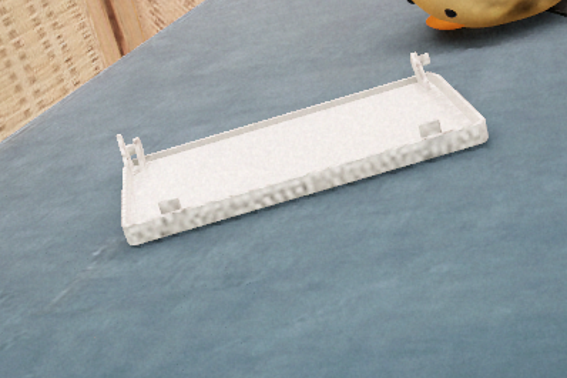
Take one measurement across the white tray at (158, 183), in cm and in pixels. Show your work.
Actual size ≈ 14.7 cm
Edge pixels: (122, 191), (459, 94)
Size in pixels = √((459 − 122)² + (191 − 94)²) = 351 px
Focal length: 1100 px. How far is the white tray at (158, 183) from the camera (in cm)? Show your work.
Distance = focal length × actual size / size in pixels = 1100 × 14.7 / 351 = 46.1 cm
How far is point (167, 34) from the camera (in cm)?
74.6
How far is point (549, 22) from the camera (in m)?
0.53
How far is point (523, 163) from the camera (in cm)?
38.3
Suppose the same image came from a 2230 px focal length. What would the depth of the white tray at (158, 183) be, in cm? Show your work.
Distance = focal length × actual size / size in pixels = 2230 × 14.7 / 351 = 93.4 cm
